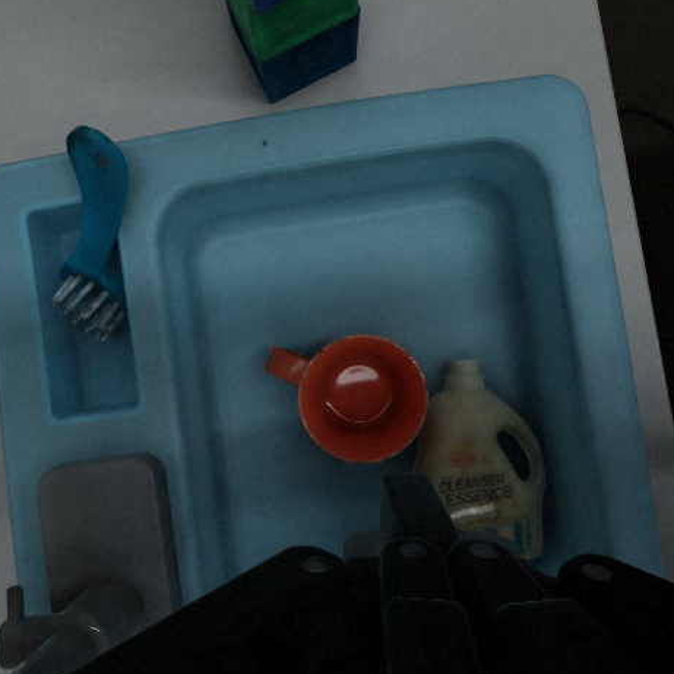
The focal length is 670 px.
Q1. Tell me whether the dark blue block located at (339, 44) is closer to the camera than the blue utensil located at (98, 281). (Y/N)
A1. N

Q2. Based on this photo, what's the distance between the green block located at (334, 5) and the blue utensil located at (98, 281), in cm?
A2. Best guess: 16.7 centimeters.

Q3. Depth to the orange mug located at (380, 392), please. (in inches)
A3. 13.3 inches from the camera.

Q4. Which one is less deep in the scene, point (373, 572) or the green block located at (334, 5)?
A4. It's point (373, 572).

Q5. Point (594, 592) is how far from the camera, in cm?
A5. 11.2 centimeters.

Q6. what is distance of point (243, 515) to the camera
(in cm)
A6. Estimated at 33.0 centimeters.

